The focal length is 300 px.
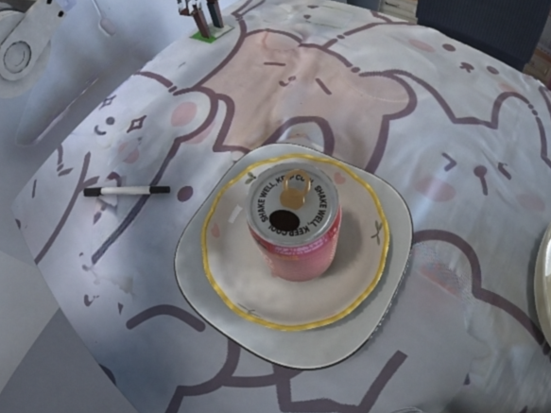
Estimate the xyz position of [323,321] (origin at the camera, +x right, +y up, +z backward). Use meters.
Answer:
(0.034, -0.080, -0.196)

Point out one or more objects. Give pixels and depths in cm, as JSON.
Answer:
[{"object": "red drink can", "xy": [309, 205], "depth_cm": 18.6}, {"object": "black white marker pen", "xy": [120, 190], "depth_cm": 33.4}]

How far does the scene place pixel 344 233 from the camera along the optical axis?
0.26 meters

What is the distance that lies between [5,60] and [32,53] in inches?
0.91

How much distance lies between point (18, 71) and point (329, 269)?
29.7cm

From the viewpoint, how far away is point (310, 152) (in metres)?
0.29

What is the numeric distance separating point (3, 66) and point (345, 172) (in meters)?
0.28

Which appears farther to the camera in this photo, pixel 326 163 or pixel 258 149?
pixel 258 149

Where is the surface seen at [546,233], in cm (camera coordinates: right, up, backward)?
(25.7, -2.7, -19.9)

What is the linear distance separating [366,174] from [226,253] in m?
0.15

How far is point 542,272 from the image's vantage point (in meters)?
0.18

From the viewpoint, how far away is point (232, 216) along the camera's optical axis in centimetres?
27.2

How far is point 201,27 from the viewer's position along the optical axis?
45.9 cm

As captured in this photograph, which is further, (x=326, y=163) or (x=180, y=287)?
(x=326, y=163)

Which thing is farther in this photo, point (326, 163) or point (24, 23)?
point (326, 163)

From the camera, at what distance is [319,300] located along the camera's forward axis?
23.6 cm

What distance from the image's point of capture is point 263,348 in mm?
214

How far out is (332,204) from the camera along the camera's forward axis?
0.19 meters
